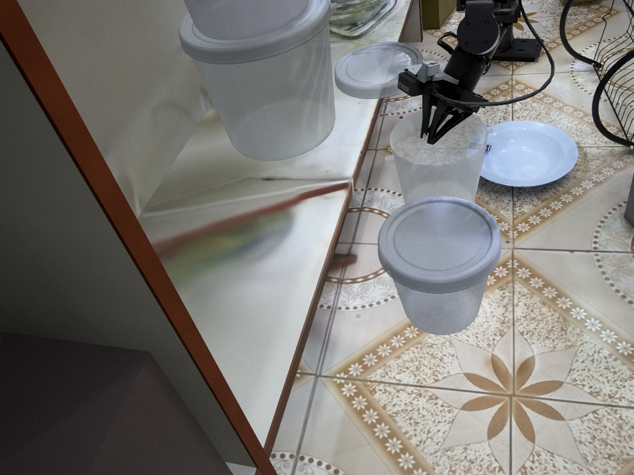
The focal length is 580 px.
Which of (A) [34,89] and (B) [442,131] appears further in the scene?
(B) [442,131]

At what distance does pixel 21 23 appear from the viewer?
0.286 m

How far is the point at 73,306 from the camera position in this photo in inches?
18.05

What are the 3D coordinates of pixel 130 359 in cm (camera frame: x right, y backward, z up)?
(-14.2, -44.4, -9.3)

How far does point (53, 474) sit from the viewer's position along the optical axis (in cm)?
38.7

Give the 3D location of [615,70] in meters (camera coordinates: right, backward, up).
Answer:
(0.503, -0.983, 0.282)

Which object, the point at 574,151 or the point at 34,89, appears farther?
the point at 574,151

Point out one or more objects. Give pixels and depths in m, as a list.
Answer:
- black wire dish rack (595, 108): 1.037 m
- plate (507, 145): 1.159 m

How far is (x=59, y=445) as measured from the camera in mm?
402

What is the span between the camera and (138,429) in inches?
17.19

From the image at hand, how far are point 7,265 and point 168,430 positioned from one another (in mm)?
181

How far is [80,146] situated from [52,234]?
0.089 m

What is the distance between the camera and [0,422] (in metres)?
0.425

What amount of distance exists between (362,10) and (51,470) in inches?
43.67

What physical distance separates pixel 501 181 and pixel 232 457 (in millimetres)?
695

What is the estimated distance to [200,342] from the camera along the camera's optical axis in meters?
0.479

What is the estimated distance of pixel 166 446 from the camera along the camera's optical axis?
477 mm

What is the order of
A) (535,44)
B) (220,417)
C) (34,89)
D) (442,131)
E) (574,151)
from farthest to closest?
(535,44) → (574,151) → (442,131) → (220,417) → (34,89)
